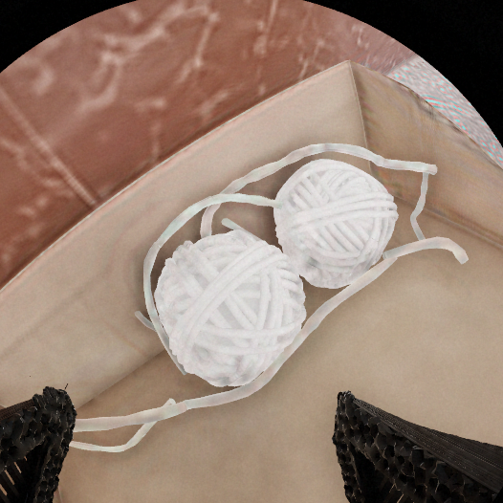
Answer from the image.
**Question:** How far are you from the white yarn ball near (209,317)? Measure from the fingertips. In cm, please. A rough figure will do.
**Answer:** 4cm

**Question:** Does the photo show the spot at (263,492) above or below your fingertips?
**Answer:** below

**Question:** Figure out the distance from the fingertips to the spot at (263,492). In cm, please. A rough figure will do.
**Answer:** 7cm

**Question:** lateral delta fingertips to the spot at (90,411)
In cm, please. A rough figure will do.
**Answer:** 8cm to the left

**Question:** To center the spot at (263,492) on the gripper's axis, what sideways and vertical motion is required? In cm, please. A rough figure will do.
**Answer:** 3cm to the right and 6cm down

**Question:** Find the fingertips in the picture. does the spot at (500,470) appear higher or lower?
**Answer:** lower

